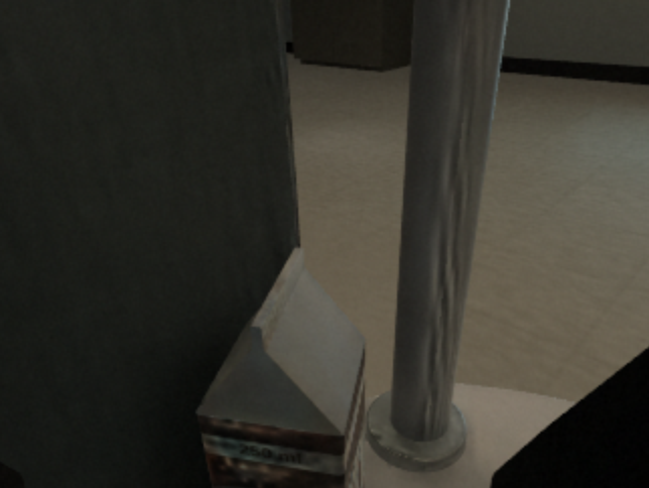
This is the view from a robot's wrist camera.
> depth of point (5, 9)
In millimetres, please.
Looks like 96 millimetres.
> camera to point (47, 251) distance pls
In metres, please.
0.114 metres.
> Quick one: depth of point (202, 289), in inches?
Depth: 5.9 inches.
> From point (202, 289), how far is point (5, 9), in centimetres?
About 8.3 centimetres.
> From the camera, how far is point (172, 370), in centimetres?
Looks like 15.1 centimetres.
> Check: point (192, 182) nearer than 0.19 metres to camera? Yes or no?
Yes
